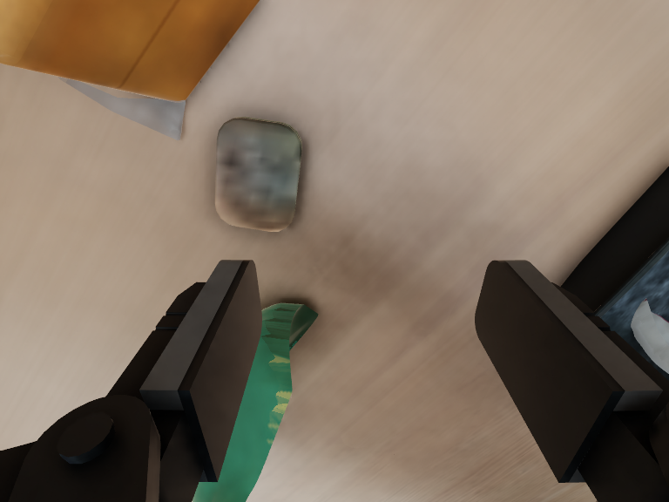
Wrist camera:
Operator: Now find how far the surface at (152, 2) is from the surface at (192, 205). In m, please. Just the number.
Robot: 0.090
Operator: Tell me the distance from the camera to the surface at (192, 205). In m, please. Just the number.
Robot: 0.175
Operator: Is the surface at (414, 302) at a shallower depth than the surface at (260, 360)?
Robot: No
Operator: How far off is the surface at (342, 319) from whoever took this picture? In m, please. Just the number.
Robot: 0.212
